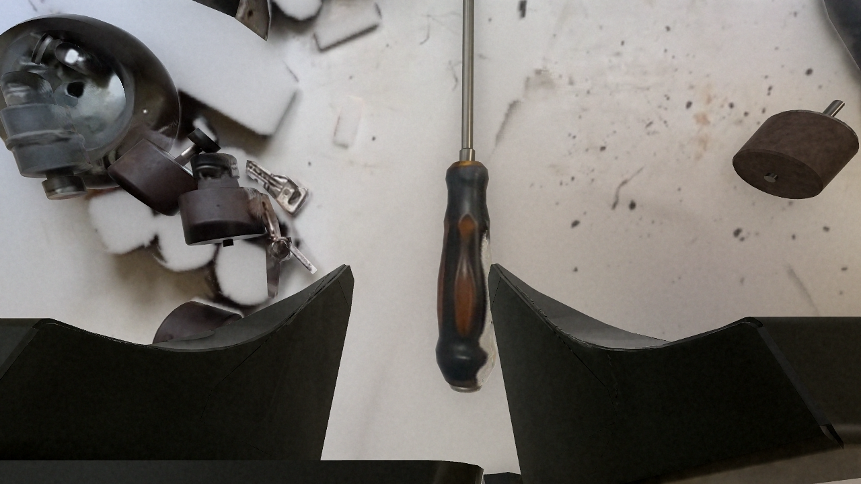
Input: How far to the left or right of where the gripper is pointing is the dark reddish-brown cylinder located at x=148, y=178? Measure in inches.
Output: 5 inches to the left
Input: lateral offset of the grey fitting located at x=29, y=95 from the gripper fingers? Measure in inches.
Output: 7 inches to the left
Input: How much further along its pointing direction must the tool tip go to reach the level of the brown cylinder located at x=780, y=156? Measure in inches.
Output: 2 inches
